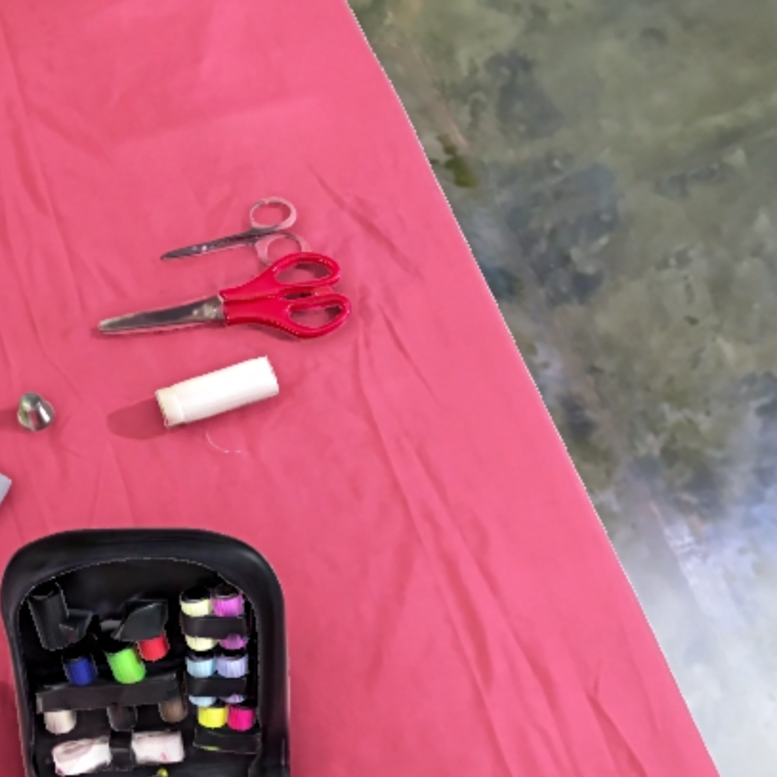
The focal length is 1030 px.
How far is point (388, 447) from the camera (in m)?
0.556
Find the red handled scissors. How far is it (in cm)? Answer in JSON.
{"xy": [266, 300], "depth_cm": 58.4}
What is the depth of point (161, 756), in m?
0.459
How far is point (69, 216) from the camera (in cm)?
61.8
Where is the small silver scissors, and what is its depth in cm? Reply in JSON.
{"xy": [191, 251], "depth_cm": 60.3}
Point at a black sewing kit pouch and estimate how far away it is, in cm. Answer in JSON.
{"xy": [151, 707], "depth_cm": 45.6}
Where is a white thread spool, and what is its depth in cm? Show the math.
Location: (182, 396)
Edges: (160, 412), (274, 374)
Size in pixels = √((274 − 160)² + (412 − 374)²) = 120 px
Physical size ≈ 6.4 cm
Depth = focal length × physical size ÷ size in pixels = 1030 × 6.4 ÷ 120 = 54.9 cm
